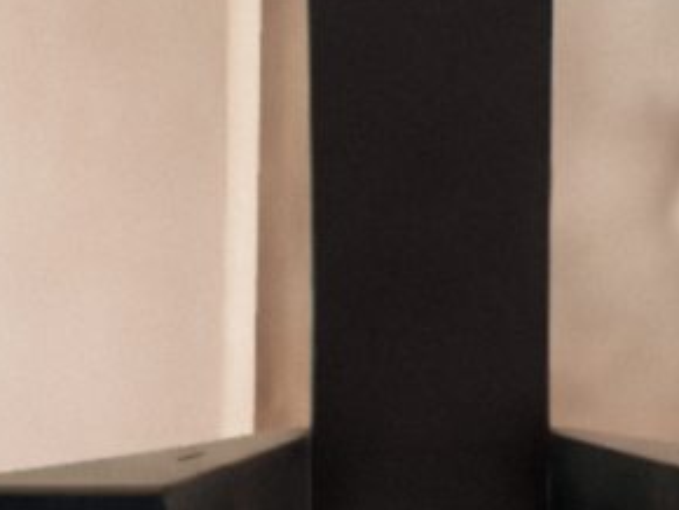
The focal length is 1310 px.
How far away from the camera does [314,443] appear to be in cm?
16.5

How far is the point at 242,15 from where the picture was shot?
0.201 m

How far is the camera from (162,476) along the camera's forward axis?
110 mm

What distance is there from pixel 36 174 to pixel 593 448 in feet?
0.313

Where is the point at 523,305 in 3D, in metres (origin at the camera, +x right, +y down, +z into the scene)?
(0.023, 0.006, 0.161)

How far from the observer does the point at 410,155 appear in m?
0.158

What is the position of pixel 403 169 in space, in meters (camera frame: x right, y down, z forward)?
(0.008, -0.010, 0.159)

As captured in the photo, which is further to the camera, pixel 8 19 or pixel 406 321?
pixel 8 19

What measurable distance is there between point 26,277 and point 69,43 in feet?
0.118

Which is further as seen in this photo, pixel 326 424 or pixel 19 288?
pixel 19 288

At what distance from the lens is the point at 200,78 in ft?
0.627

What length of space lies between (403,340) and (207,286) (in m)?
0.045

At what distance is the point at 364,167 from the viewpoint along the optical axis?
159 millimetres

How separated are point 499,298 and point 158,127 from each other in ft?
0.202

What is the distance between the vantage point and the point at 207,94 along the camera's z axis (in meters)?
0.192

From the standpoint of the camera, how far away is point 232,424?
211 mm
